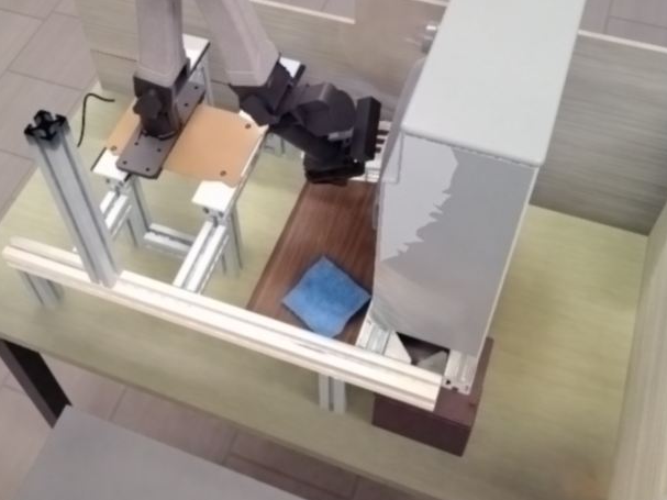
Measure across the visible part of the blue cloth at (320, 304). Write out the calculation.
True span ≈ 10.2 cm
Edges: (304, 323), (347, 275)
Apparent span = √((347 - 304)² + (323 - 275)²) = 64 px
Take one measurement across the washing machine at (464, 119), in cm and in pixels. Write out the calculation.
True span ≈ 14.3 cm
Edges: (409, 101), (548, 147)
Apparent span = √((548 - 409)² + (147 - 101)²) = 146 px
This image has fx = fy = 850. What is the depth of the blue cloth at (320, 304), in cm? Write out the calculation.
Depth = focal length · true span / apparent span = 850 · 10.2 / 64 = 135.5 cm
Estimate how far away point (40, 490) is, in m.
1.257
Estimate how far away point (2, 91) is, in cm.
280.1
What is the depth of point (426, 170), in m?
0.889
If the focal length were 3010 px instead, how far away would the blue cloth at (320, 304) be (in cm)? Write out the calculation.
Depth = focal length · true span / apparent span = 3010 · 10.2 / 64 = 479.7 cm
